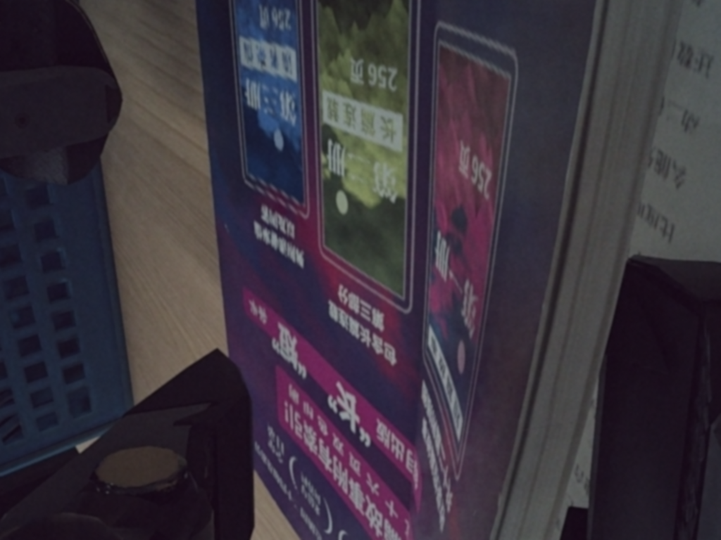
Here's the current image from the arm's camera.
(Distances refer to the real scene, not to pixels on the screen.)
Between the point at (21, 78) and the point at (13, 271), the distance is 0.176 meters.
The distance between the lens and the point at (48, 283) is 0.392 meters.
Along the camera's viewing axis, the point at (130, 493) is 0.065 meters out.
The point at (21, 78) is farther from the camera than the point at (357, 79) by 0.070 meters.
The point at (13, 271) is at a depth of 0.377 meters.
